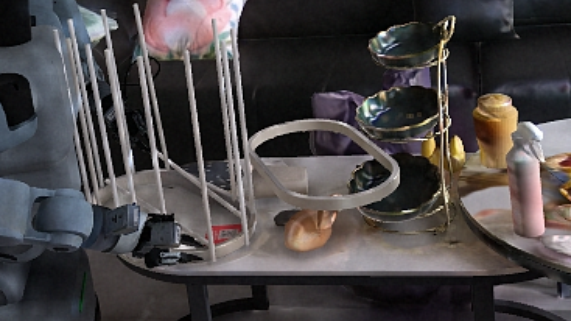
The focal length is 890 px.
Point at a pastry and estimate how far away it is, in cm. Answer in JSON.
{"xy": [316, 226], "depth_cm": 167.0}
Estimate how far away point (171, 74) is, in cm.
291.1
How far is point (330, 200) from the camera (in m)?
1.65
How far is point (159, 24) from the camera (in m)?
3.02
